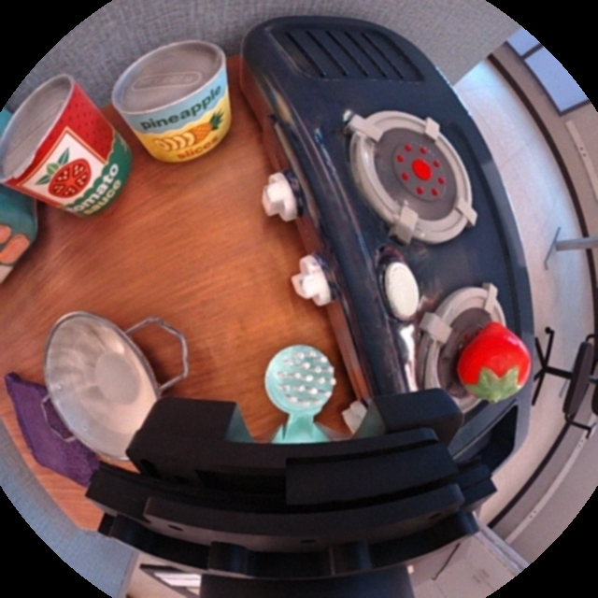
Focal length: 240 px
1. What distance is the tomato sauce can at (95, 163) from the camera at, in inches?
The camera sees the tomato sauce can at (95, 163) at a depth of 3.4 inches.
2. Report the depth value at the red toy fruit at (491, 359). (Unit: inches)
The camera is separated from the red toy fruit at (491, 359) by 3.3 inches.
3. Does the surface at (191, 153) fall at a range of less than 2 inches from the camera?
No
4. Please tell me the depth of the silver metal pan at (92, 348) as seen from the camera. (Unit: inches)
The silver metal pan at (92, 348) lies at roughly 4.8 inches from the camera.
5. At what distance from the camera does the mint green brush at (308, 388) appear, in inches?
From the viewpoint of this photo, the mint green brush at (308, 388) is 4.9 inches away.
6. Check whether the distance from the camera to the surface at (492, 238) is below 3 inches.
No
